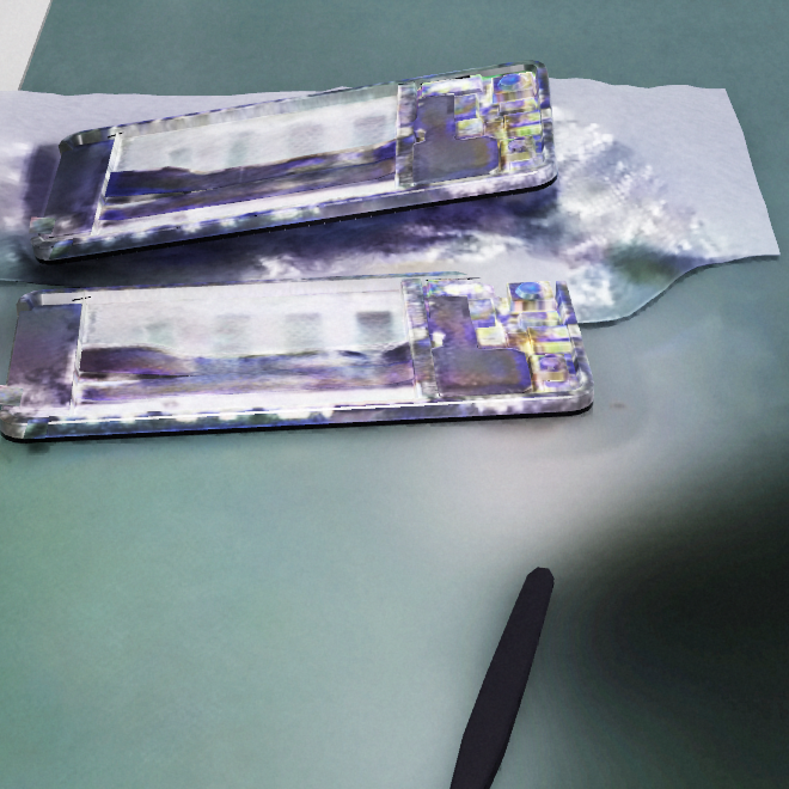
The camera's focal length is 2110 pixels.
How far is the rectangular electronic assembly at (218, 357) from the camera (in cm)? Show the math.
Actual size ≈ 16.4 cm
Edge pixels: (8, 368), (582, 339)
Size in pixels = √((582 − 8)² + (368 − 339)²) = 575 px
Distance from the camera = focal length × actual size ÷ size in pixels = 2110 × 16.4 ÷ 575 = 60.2 cm
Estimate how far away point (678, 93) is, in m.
0.752
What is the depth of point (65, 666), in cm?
49.5
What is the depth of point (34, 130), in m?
0.730
